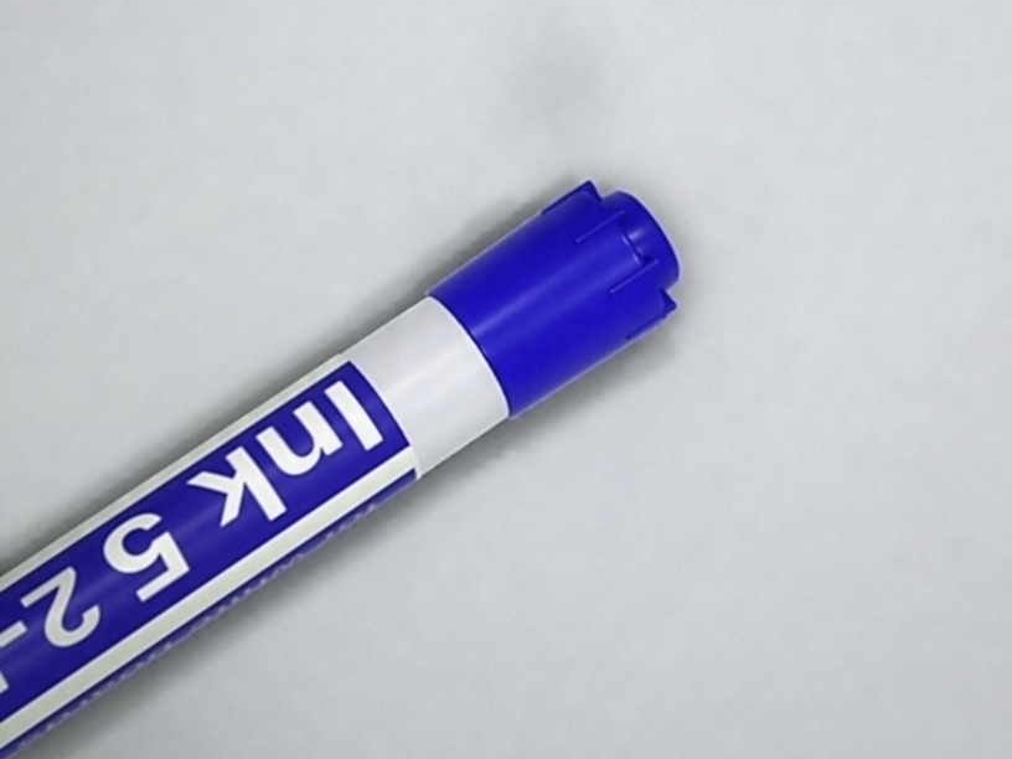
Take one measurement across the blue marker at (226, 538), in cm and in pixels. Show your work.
Physical size ≈ 1.7 cm
Opposite edges: (175, 462), (259, 586)
Size in the image = sqrt((259 - 175)^2 + (586 - 462)^2) = 150 px
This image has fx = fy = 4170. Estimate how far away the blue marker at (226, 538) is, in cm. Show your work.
Distance = focal length * physical size / size in the image = 4170 * 1.7 / 150 = 47.3 cm
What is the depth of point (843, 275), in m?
0.517
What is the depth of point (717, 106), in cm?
52.1
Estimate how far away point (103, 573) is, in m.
0.477
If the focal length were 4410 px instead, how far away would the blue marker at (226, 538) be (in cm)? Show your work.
Distance = focal length * physical size / size in the image = 4410 * 1.7 / 150 = 50.0 cm
